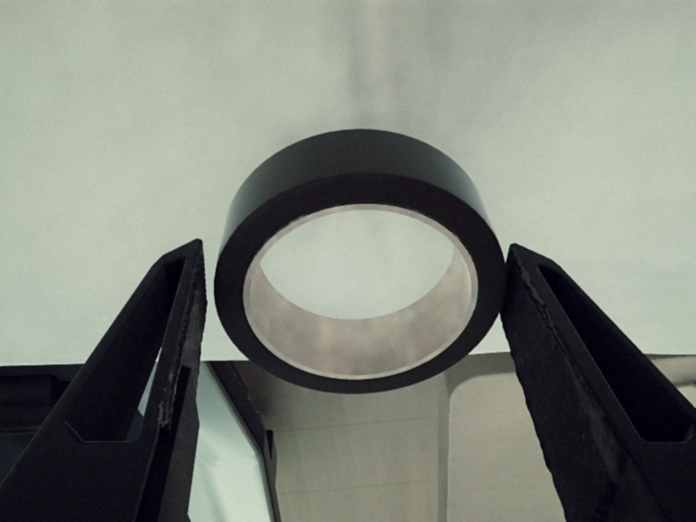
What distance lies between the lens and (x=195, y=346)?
103mm

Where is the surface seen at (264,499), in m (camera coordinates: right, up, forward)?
(-0.102, -0.291, 0.763)

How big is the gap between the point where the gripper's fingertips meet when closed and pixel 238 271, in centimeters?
2.6

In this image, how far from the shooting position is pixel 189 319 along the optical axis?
9.5 cm

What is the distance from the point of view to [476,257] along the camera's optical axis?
0.356 ft

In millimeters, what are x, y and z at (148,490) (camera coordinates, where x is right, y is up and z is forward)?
(-22, -25, 68)

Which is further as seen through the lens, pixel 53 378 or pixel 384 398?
pixel 384 398

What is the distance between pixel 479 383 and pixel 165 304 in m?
0.224

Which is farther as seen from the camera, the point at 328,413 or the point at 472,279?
the point at 328,413

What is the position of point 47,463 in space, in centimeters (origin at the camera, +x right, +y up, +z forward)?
(-3.3, -2.2, 6.8)

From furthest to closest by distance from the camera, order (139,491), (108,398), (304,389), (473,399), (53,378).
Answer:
(304,389), (53,378), (473,399), (108,398), (139,491)

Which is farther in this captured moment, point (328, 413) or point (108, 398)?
point (328, 413)

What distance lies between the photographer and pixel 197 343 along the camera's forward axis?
107 millimetres

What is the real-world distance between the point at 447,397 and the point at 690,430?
0.246 metres

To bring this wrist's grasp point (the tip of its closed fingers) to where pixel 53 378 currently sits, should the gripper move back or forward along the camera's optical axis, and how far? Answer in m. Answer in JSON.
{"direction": "forward", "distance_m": 0.523}

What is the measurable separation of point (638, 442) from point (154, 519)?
56 mm

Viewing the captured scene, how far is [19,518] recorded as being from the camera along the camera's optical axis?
0.204ft

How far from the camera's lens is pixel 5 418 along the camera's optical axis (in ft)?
2.125

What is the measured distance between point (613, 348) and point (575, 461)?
1.9 cm

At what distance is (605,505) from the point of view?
0.264ft

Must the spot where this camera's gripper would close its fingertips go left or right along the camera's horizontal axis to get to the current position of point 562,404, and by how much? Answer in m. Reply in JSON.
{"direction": "right", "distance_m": 0.030}

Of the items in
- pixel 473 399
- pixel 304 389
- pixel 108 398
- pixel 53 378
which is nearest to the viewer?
pixel 108 398

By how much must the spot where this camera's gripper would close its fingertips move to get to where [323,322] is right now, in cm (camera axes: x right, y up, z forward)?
(-0.7, -1.4, 1.2)

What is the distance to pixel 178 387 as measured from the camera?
0.084 metres

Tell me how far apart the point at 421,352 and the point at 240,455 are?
0.628 metres

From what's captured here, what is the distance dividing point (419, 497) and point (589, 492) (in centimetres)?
123.5

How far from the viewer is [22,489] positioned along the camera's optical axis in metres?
0.065
